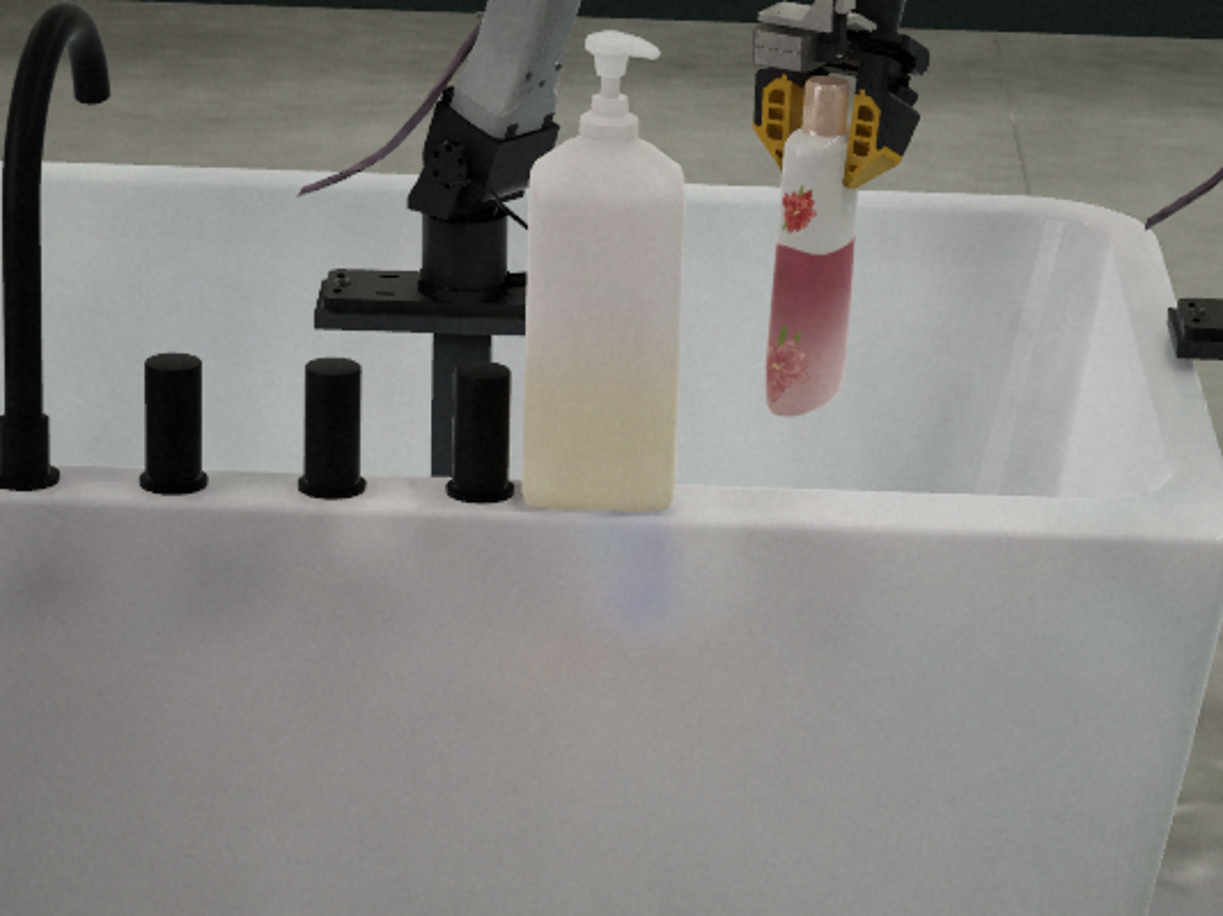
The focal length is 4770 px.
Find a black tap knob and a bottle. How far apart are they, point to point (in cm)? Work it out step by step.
Black tap knob: at (340, 460), depth ≈ 309.7 cm
Bottle: at (822, 292), depth ≈ 310.3 cm
Difference in the image plane ≈ 33.2 cm
Depth difference = 310.3 - 309.7 = 0.6 cm
Total distance = √(difference in the image plane² + depth difference²) = √(33.2² + 0.6²) = 33.2 cm
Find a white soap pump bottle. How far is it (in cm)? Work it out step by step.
Pixel: (609, 184)
Opposite edges: (597, 509), (612, 30)
Span in pixels = √((612 - 597)² + (509 - 30)²) = 479 px
Real span ≈ 31.4 cm
Depth = focal length × real span / span in pixels = 4770 × 31.4 / 479 = 312.7 cm
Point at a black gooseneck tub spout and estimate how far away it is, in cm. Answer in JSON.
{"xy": [19, 242], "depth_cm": 304.7}
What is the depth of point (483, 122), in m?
3.345
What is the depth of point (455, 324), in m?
3.409
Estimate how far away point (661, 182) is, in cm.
302.6
